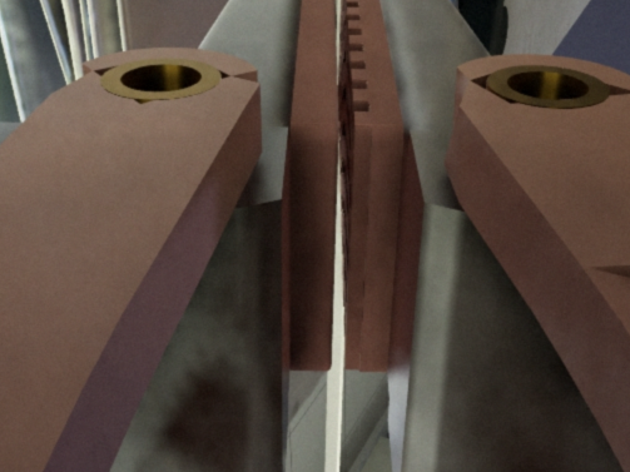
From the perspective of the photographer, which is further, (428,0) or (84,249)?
(428,0)

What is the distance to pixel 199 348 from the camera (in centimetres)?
4.6

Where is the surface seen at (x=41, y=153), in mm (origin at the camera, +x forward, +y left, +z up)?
(36, 11, 3)

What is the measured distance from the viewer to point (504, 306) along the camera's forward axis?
0.147ft

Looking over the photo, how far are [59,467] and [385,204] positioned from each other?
1.46 inches

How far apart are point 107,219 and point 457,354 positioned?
22 mm

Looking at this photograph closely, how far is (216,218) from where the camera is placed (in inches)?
1.46

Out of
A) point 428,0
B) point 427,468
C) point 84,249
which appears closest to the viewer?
point 84,249

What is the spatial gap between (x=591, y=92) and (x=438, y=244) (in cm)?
1.1

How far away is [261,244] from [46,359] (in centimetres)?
2.0

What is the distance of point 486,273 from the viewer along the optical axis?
0.04m

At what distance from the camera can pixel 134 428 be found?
0.161ft

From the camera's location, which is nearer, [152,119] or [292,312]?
[152,119]

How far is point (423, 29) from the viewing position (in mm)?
69

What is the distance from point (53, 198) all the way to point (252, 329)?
1.6cm

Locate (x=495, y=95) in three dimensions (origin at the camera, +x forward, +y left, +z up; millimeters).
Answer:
(43, -9, 7)

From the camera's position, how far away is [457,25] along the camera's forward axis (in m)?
0.07

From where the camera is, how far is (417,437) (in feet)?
0.16

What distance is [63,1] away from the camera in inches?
6.70

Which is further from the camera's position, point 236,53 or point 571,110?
point 236,53

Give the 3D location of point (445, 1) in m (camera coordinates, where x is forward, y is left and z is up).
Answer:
(0.076, -0.011, 0.020)

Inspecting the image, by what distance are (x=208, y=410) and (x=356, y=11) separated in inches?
1.62

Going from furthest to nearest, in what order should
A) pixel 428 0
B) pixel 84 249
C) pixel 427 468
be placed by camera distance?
pixel 428 0 > pixel 427 468 > pixel 84 249
